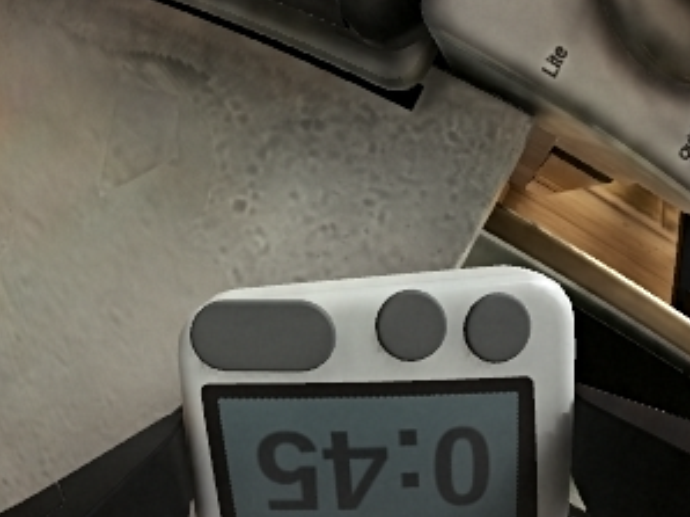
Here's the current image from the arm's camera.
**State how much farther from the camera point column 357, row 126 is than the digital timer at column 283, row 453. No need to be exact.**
Approx. 8 centimeters

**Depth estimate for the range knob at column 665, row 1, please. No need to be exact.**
Approx. 12 centimeters

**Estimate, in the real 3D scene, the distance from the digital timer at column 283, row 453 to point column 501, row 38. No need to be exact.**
Approx. 11 centimeters

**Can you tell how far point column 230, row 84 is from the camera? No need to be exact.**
Approx. 19 centimeters

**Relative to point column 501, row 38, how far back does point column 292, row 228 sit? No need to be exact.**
Approx. 5 centimeters

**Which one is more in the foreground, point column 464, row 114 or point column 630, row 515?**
Point column 630, row 515

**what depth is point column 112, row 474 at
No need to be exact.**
Approx. 8 centimeters

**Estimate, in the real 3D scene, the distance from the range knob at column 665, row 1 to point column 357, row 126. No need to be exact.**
Approx. 9 centimeters

